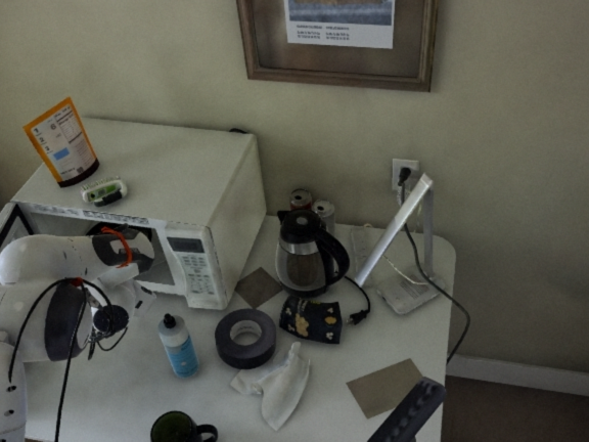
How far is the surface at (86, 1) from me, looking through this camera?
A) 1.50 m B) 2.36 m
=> A
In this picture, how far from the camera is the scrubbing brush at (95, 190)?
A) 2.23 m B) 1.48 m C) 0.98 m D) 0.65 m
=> B
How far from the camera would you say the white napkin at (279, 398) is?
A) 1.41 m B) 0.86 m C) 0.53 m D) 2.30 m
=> A
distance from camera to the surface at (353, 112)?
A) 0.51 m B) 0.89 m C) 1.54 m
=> C
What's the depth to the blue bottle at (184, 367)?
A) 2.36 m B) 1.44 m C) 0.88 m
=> B
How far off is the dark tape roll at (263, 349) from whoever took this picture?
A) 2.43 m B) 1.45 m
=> B
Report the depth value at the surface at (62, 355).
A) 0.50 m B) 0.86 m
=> B
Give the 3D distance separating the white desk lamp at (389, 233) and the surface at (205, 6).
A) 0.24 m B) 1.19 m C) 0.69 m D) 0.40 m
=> C
